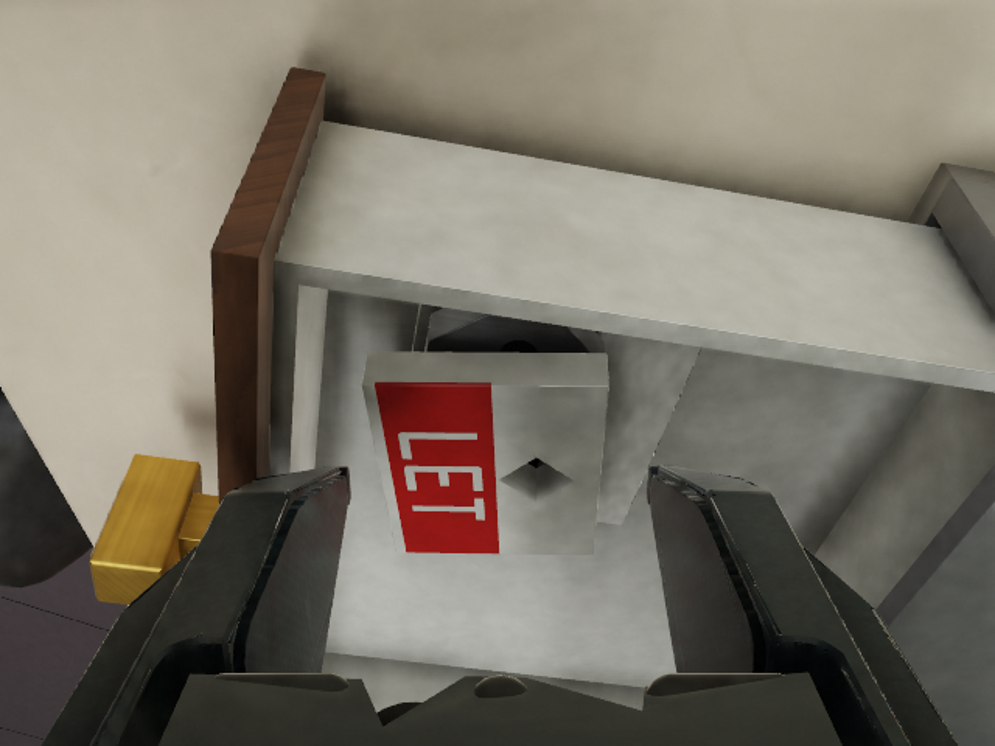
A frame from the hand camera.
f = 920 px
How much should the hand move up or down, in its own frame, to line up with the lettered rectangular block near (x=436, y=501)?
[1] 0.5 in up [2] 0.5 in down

[2]

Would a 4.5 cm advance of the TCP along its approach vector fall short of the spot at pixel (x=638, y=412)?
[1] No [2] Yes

[1]

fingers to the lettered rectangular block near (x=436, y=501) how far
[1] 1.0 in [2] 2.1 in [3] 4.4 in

[1]

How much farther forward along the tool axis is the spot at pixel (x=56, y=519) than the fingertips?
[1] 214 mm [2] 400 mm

[1]

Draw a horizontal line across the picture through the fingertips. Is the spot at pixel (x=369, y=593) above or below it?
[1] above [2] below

[2]

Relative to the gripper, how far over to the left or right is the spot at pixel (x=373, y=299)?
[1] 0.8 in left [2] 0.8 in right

[1]

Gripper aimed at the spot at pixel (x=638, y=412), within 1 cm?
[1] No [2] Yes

[1]

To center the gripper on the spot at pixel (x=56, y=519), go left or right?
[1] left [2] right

[1]

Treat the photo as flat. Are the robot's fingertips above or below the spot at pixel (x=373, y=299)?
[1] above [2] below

[2]

